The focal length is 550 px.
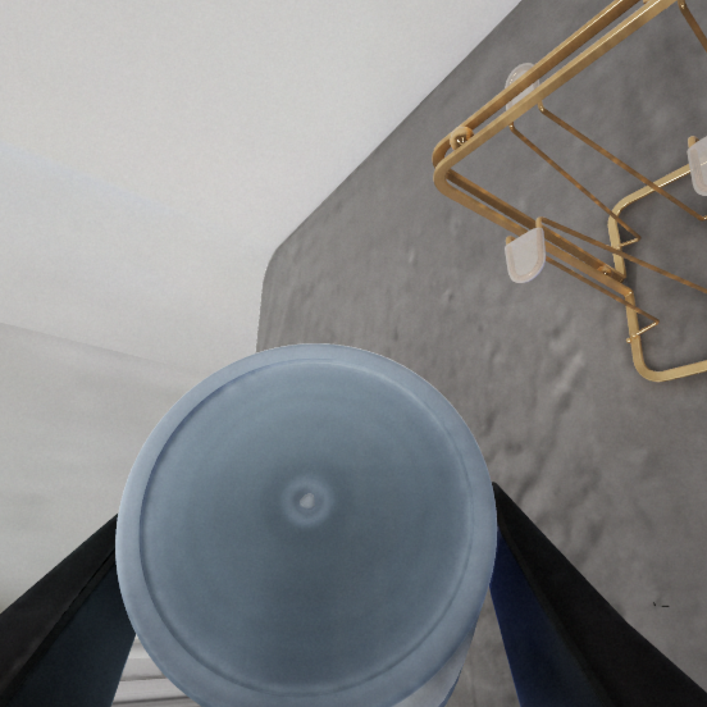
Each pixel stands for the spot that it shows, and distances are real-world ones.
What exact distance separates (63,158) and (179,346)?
578mm

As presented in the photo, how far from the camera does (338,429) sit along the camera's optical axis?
0.09 metres

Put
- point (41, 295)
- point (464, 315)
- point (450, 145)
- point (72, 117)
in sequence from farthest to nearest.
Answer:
point (41, 295), point (72, 117), point (464, 315), point (450, 145)

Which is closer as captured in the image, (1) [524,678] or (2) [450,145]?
(1) [524,678]

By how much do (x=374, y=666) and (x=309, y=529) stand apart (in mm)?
20

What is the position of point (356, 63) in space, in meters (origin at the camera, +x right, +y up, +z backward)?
(0.003, 0.312, -0.584)

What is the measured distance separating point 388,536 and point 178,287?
3.287ft

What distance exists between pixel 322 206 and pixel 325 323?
19.9 centimetres

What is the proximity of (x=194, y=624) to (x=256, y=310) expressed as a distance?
3.391 feet

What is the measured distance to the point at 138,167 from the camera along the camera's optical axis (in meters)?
0.74

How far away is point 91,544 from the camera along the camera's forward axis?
0.10m

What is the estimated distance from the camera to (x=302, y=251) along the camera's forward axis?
804mm

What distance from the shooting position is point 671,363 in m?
0.32

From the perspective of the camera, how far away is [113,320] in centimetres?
114.5

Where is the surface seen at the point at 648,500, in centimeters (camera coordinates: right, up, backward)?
(16.7, -8.3, -31.2)

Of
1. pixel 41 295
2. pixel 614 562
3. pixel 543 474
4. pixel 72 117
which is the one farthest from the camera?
pixel 41 295

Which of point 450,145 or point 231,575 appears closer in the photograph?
point 231,575

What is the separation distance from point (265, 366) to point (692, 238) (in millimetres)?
324

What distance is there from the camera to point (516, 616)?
9.4 cm

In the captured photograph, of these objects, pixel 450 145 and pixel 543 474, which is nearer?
pixel 450 145

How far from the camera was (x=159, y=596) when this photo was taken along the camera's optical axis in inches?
3.08

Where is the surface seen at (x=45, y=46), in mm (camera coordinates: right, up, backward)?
(-326, 325, -577)

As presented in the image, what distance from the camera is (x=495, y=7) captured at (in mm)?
524
